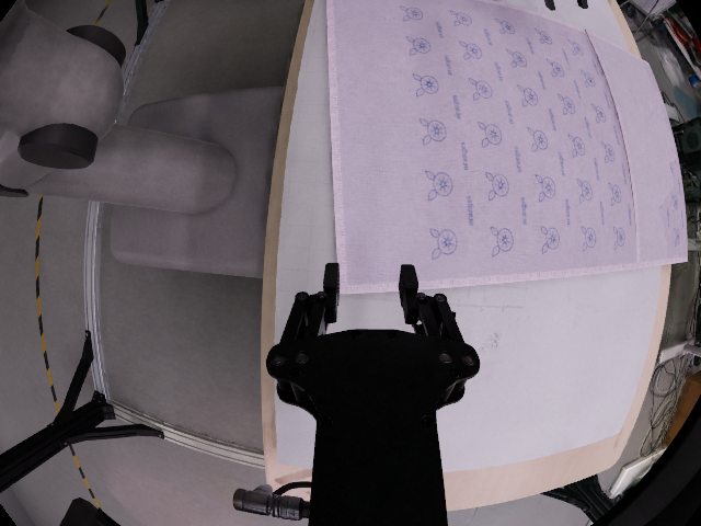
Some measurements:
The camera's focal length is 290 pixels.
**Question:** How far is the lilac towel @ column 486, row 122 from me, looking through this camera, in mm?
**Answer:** 243 mm

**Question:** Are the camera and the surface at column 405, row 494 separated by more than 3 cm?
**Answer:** yes

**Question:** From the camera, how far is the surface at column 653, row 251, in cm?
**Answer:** 24.3 cm

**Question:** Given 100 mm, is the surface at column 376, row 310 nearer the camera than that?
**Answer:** no

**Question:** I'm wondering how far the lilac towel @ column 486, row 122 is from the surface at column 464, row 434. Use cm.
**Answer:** 32.3 cm

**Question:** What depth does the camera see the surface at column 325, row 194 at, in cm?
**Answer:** 25.2 cm

